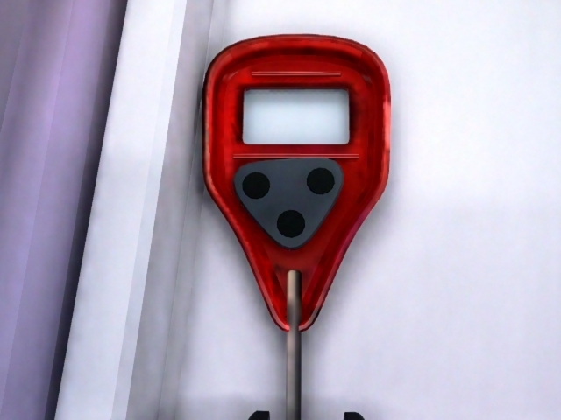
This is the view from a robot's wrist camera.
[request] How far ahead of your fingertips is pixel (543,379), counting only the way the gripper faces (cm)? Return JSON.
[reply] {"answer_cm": 1.5}
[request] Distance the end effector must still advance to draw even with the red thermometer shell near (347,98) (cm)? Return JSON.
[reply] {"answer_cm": 5.0}
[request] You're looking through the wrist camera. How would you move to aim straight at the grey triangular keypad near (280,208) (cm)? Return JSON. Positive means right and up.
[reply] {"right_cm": -0.7, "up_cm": 3.6}
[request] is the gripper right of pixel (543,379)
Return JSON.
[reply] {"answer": false}
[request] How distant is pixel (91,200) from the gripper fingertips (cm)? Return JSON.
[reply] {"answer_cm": 6.6}
